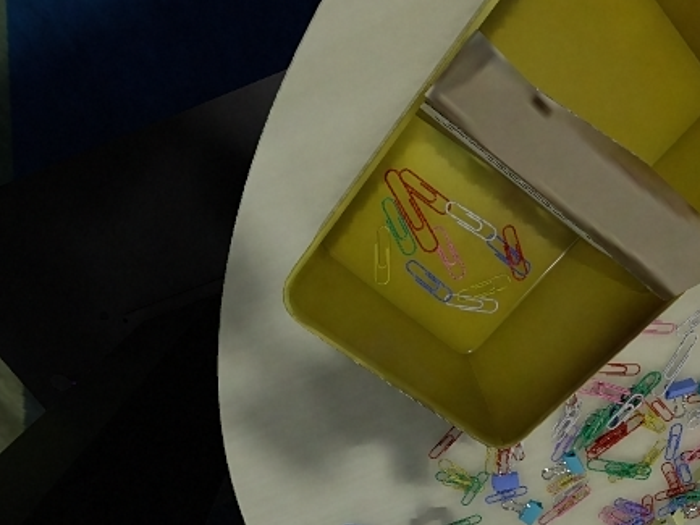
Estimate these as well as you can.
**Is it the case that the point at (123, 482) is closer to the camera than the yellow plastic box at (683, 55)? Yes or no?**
no

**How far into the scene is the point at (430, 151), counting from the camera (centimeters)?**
27.7

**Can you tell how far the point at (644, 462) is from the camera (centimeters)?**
31.3

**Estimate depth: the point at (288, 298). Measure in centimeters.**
19.7

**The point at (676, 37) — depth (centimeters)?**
25.7

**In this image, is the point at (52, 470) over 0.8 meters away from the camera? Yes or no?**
no

